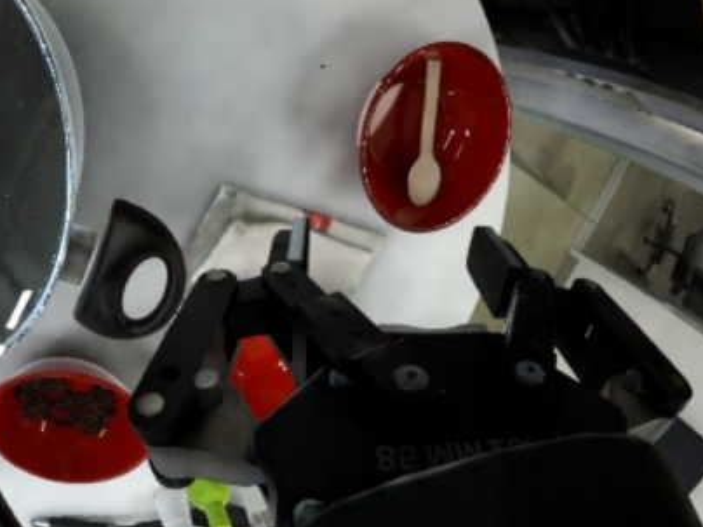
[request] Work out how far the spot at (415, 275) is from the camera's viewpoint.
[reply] around 46.3 cm
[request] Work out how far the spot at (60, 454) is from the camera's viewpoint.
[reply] around 31.2 cm
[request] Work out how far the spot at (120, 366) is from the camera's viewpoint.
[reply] around 33.5 cm
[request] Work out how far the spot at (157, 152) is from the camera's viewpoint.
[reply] around 26.6 cm
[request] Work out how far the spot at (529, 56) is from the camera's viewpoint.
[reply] around 69.6 cm
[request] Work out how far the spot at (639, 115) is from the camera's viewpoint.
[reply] around 50.1 cm
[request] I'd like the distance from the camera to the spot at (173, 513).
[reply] around 42.1 cm
